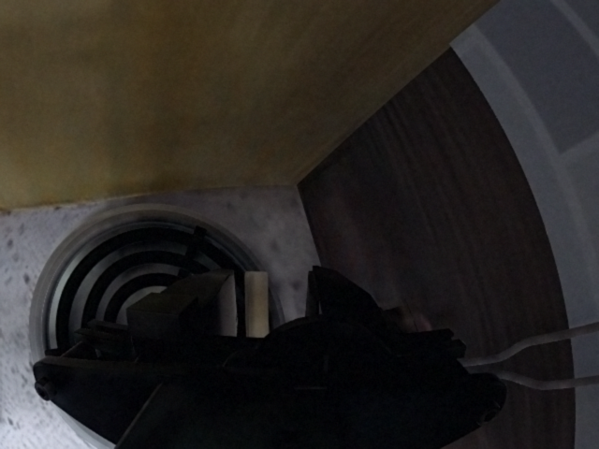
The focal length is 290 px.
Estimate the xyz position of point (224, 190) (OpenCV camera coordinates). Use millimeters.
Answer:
(-46, -21, 175)

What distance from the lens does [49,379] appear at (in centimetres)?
4.0

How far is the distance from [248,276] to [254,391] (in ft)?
0.29

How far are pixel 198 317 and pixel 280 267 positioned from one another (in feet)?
0.37

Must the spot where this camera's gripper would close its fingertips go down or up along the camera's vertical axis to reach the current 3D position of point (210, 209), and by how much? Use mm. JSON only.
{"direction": "up", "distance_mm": 36}

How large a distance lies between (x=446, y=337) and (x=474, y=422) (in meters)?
0.03

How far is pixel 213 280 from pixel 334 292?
0.04 m

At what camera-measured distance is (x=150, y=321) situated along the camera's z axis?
0.178 feet

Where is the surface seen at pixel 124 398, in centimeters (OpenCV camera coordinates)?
(-3.2, 3.1, 4.0)

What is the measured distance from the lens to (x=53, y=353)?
0.09 metres

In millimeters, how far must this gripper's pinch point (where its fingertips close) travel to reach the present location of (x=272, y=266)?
69

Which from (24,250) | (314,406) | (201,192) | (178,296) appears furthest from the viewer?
(201,192)

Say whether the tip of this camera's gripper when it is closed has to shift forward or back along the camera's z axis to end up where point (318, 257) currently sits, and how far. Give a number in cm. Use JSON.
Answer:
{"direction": "forward", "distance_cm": 8.8}

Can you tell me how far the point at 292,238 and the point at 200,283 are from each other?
0.366 ft

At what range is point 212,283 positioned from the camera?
7.9 cm

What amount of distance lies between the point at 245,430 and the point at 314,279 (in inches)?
2.12

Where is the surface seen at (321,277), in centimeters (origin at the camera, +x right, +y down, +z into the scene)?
(0.7, 1.6, 8.6)

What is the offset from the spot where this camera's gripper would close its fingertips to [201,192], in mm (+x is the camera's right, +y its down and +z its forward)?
(-49, -47, 62)

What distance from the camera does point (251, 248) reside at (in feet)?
0.56

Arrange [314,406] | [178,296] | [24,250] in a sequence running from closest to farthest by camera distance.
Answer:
[314,406] → [178,296] → [24,250]

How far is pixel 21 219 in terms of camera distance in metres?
0.11

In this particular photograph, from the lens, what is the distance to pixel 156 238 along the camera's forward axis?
0.423 feet

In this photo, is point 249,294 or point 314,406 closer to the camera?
point 314,406

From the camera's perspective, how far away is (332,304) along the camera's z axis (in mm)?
64

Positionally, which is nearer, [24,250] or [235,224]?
[24,250]

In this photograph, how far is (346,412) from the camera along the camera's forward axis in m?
0.04

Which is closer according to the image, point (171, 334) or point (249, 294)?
point (171, 334)
